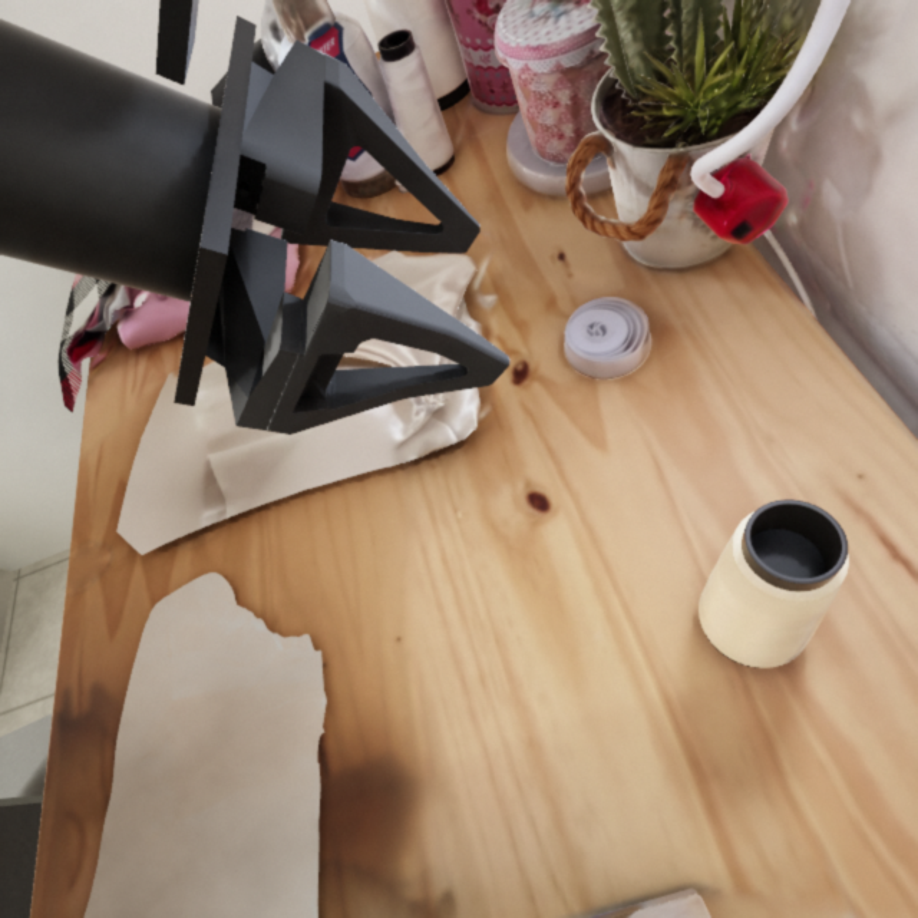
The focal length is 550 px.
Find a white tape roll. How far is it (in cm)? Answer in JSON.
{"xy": [617, 323], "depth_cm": 39.8}
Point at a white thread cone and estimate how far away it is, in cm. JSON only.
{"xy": [398, 72], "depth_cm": 48.1}
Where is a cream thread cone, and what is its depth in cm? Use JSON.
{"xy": [763, 627], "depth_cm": 24.4}
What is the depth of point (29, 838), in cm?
57.1
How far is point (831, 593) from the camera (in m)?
0.213
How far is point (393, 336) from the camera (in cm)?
15.5
